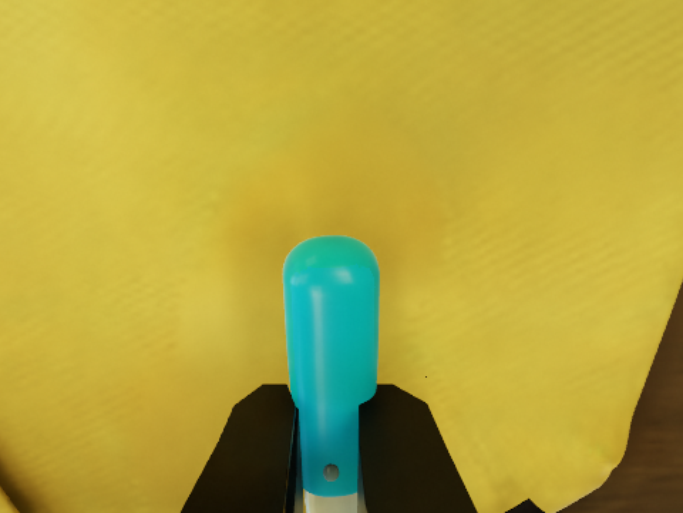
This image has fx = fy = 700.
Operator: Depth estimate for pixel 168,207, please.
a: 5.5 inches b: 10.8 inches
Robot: a
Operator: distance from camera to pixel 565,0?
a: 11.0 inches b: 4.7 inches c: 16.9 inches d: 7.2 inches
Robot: b
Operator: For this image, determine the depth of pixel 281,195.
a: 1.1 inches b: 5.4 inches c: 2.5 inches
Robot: b
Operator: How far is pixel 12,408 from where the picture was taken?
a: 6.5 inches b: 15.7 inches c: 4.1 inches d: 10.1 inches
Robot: a
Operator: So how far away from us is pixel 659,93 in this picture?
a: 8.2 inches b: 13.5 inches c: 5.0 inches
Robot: c
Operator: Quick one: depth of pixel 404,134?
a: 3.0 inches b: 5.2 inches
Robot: b
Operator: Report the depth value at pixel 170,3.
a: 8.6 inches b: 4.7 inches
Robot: b
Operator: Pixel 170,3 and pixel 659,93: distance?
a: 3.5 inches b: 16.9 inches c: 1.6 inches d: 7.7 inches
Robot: a
